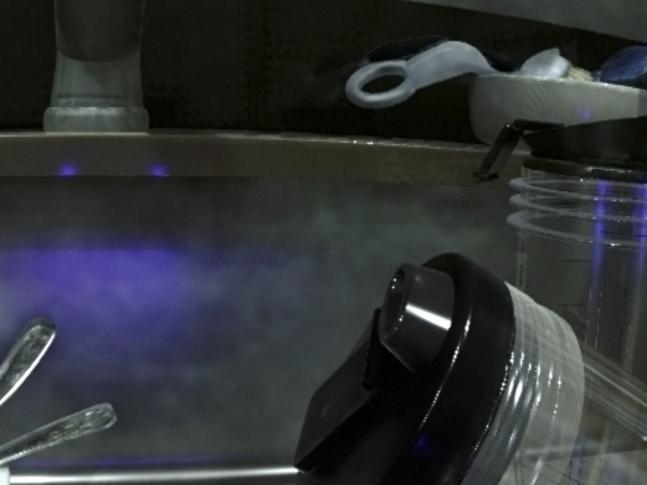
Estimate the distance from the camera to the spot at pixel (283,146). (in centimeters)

36.4cm

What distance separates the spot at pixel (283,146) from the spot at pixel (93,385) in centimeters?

15.4cm

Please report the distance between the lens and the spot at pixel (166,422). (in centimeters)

38.1cm

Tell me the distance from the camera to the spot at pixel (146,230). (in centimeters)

36.7cm

